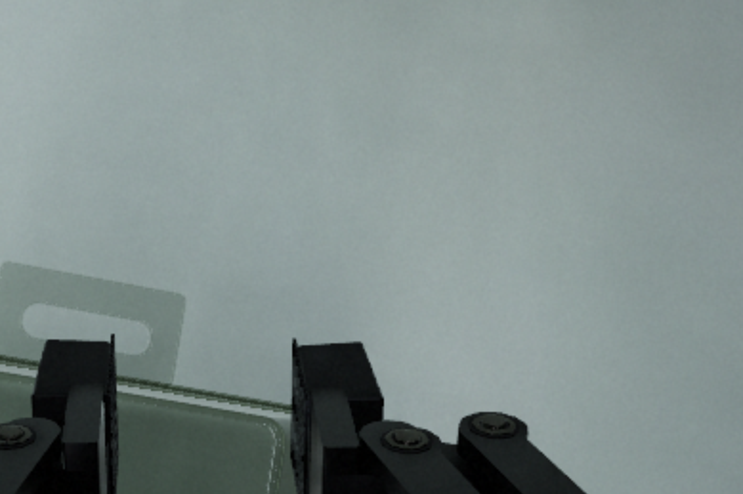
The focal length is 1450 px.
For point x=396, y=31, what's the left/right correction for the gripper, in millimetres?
48 right

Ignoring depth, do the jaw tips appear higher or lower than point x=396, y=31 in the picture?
lower

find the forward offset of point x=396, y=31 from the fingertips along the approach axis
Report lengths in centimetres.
16.5

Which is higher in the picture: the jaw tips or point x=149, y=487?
the jaw tips

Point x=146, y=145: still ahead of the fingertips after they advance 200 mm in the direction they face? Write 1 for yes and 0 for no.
0

